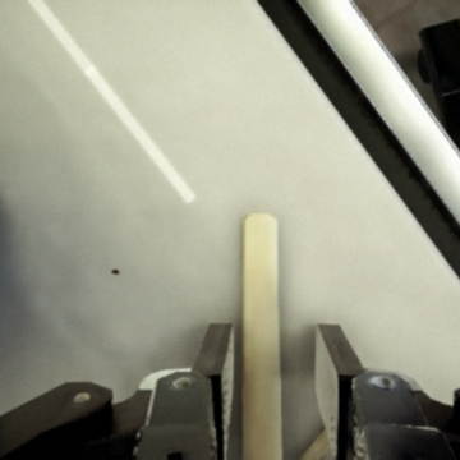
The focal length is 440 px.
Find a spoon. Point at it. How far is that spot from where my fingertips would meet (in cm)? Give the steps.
Where the fingertips would meet: at (273, 354), depth ≈ 13.5 cm
Spoon: at (260, 390), depth ≈ 13.4 cm
Forward = object depth - fingertip depth = 13.4 - 13.5 = -0.1 cm
Right of the fingertips ≈ -0.4 cm
Down from the fingertips ≈ 1.0 cm
Distance = √(forward² + right² + down²) = √((-0.1)² + (-0.4)² + 1.0²) = 1.1 cm
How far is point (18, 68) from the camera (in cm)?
13.0
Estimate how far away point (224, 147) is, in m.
0.13
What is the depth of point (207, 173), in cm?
13.4
